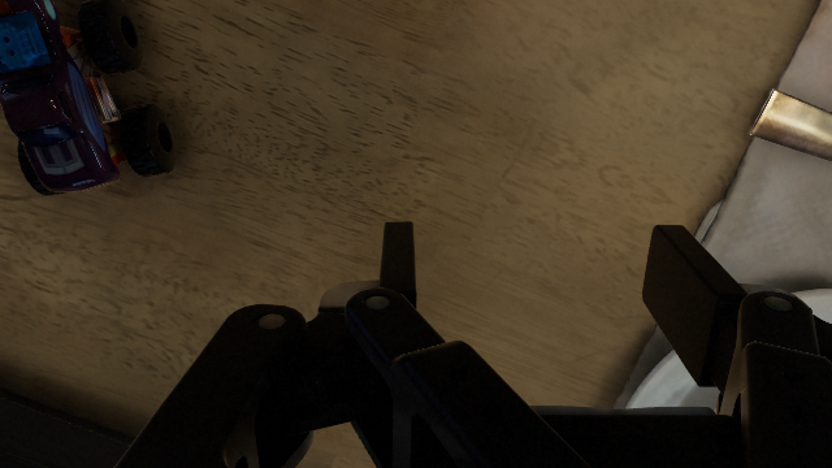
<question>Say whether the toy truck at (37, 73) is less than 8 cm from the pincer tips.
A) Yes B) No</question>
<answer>B</answer>
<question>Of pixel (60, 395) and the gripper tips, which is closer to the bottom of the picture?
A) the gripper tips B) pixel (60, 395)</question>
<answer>B</answer>
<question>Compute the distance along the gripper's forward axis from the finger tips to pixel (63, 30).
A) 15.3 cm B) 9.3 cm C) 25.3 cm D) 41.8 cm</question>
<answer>B</answer>
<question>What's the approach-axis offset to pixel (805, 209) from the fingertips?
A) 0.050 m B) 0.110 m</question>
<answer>B</answer>
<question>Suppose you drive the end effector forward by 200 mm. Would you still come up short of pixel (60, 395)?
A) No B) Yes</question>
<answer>A</answer>
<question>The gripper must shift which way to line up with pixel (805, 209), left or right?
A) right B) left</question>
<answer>A</answer>
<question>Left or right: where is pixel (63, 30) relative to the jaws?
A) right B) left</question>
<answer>B</answer>
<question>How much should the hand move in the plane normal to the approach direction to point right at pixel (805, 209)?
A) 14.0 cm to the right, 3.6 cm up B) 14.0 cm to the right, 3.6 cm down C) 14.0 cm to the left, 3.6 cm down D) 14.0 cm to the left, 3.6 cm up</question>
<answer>B</answer>
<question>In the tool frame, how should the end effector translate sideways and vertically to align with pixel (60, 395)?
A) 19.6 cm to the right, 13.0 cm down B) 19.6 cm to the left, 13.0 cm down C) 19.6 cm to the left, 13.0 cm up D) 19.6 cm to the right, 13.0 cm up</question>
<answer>B</answer>
